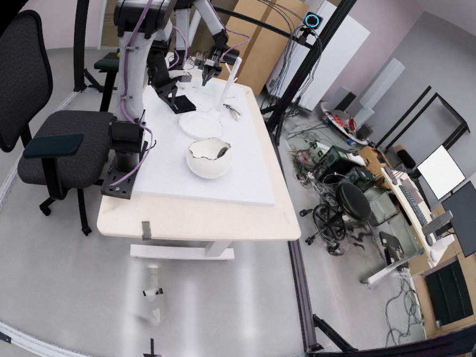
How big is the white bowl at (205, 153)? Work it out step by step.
Actual size ~ 12.9 cm
Opposite edges: (187, 163), (232, 153)
Size in pixels = sqrt((232 - 187)**2 + (163 - 153)**2) = 46 px
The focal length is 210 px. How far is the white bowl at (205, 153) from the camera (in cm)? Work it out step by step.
Depth = focal length * actual size / size in pixels = 210 * 12.9 / 46 = 58.9 cm
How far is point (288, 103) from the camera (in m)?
1.85
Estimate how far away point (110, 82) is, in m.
0.73
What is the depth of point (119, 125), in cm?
36.3
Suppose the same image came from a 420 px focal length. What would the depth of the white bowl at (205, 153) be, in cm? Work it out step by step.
Depth = focal length * actual size / size in pixels = 420 * 12.9 / 46 = 117.8 cm
